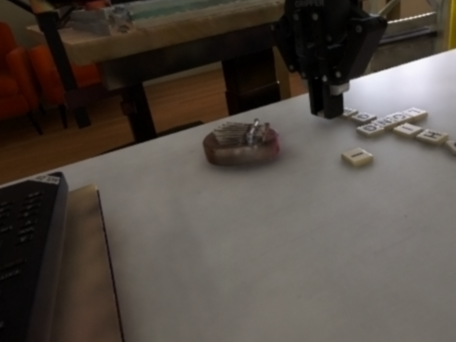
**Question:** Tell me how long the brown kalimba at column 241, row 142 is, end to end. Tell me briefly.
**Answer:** Maybe 0.068 meters.

